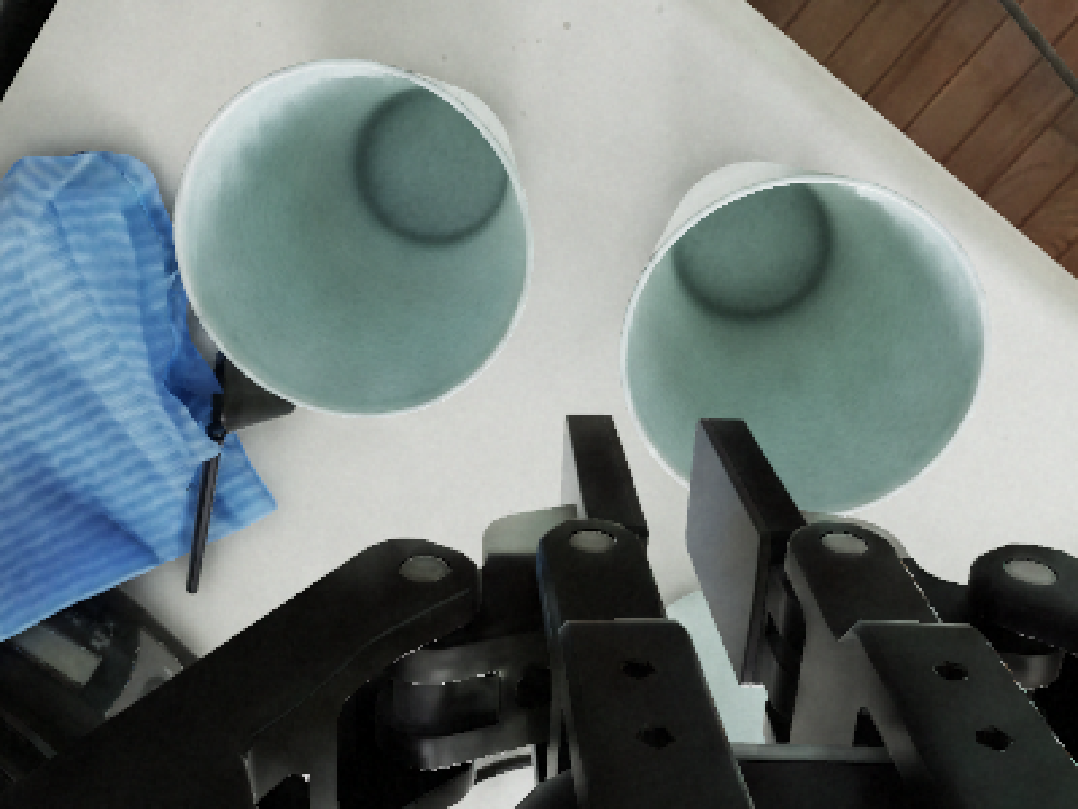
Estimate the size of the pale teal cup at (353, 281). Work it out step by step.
True span ≈ 9.0 cm
Opposite edges: (353, 60), (353, 417)
Span in pixels = 417 − 60 = 357 px
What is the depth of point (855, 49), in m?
1.230
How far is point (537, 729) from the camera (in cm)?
12.5
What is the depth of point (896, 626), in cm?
10.4
